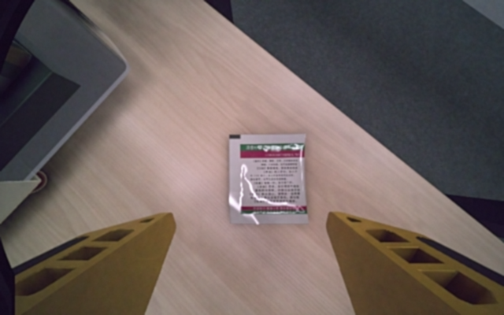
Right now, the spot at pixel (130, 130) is 14cm from the gripper tips.
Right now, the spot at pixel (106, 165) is 15cm from the gripper tips.
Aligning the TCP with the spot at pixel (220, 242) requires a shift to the left.
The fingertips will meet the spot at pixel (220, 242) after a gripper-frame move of 3cm to the left, 6cm down and 3cm forward.
